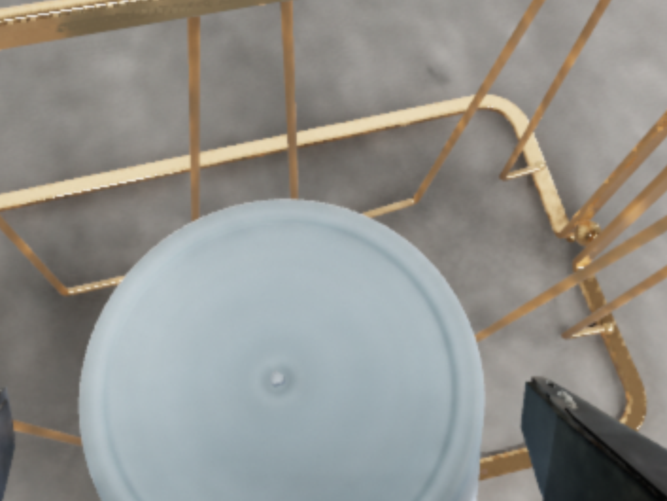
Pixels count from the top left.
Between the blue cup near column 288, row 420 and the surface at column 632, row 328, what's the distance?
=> Roughly 20 centimetres in a straight line.
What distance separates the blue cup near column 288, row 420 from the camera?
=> The camera is 11 centimetres from the blue cup near column 288, row 420.
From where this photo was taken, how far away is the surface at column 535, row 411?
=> Roughly 12 centimetres.
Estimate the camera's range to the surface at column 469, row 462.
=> Roughly 10 centimetres from the viewpoint.
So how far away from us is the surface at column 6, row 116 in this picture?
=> The camera is 28 centimetres from the surface at column 6, row 116.
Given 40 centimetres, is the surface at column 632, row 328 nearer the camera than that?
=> yes
